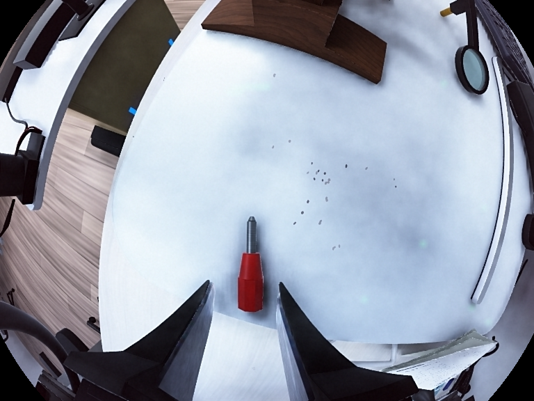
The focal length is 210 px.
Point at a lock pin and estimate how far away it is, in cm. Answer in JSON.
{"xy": [254, 279], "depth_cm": 9.7}
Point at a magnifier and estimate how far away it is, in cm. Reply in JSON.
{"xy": [464, 78], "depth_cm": 9.5}
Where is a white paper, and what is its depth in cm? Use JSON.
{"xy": [425, 367], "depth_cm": 10.4}
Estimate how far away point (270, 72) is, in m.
0.107
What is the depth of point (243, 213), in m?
0.109
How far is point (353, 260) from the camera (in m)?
0.109
